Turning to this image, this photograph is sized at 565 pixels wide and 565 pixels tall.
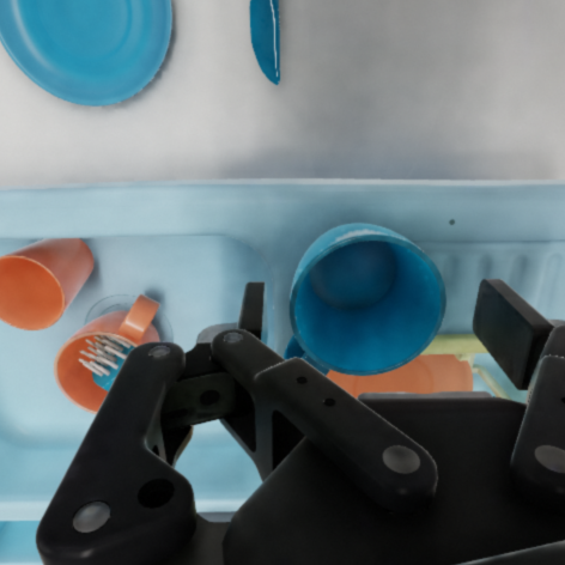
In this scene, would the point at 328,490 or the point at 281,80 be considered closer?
the point at 328,490

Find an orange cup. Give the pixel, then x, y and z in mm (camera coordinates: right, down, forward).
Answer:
(37, 274), at (-143, -4, 262)

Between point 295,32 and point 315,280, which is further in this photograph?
point 295,32

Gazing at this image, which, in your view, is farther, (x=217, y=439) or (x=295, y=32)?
(x=217, y=439)

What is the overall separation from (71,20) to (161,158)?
85 mm

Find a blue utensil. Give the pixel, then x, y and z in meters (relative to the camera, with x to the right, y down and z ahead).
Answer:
(261, 12), at (-0.012, -0.149, 0.254)

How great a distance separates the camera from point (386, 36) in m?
0.262

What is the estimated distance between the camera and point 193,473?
0.290 metres

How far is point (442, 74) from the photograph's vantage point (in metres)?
0.269

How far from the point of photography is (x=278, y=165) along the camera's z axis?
0.289 meters

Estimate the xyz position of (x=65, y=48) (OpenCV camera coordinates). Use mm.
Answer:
(-123, -132, 259)

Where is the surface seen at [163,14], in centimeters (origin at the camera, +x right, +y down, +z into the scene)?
(-6.5, -14.5, 25.0)

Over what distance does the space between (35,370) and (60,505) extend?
0.267 m

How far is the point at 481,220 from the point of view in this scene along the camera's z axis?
201 millimetres

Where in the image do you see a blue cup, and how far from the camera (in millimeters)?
(382, 307), 206 millimeters

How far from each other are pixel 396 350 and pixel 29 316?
19.0 centimetres

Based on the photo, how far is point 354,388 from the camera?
0.296 m

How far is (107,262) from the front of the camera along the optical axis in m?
0.272

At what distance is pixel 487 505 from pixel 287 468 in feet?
0.110

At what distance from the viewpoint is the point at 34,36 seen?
0.256 m
